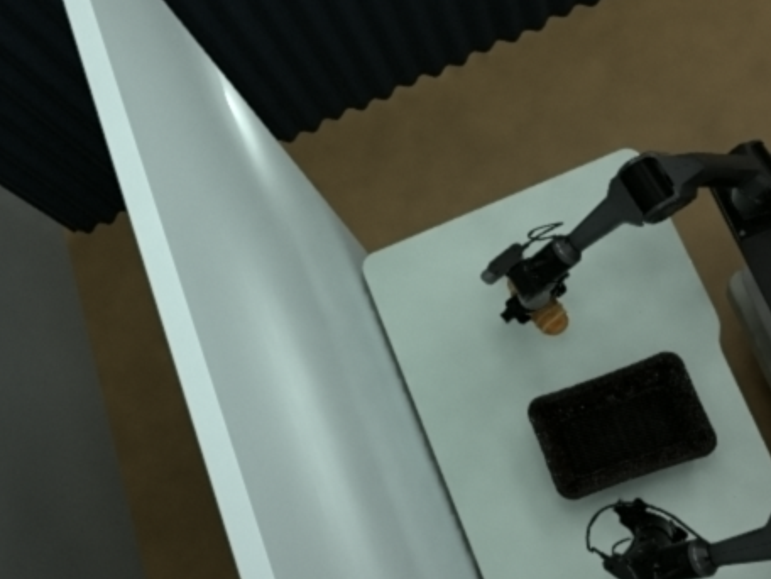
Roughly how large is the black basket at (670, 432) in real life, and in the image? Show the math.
Physical span ≈ 29.4 cm
Opposite edges: (543, 454), (699, 398)
Apparent span = √((699 − 543)² + (454 − 398)²) = 166 px
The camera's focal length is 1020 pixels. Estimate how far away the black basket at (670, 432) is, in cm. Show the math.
Distance from the camera = focal length × physical span ÷ apparent span = 1020 × 29.4 ÷ 166 = 180.7 cm
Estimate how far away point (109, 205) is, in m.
3.261
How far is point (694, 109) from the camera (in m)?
2.826
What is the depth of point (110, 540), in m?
2.884
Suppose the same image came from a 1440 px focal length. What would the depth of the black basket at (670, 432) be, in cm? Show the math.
Distance from the camera = focal length × physical span ÷ apparent span = 1440 × 29.4 ÷ 166 = 255.0 cm
